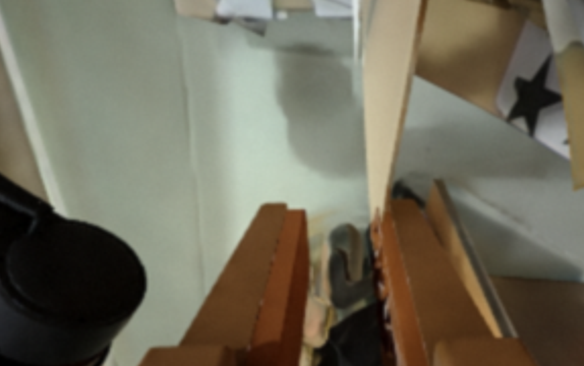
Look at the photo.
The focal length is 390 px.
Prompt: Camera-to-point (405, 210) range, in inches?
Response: 2.3

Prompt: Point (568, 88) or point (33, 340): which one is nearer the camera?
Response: point (568, 88)

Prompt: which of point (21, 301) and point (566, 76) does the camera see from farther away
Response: point (21, 301)

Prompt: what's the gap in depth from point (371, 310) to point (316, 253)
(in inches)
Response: 4.8

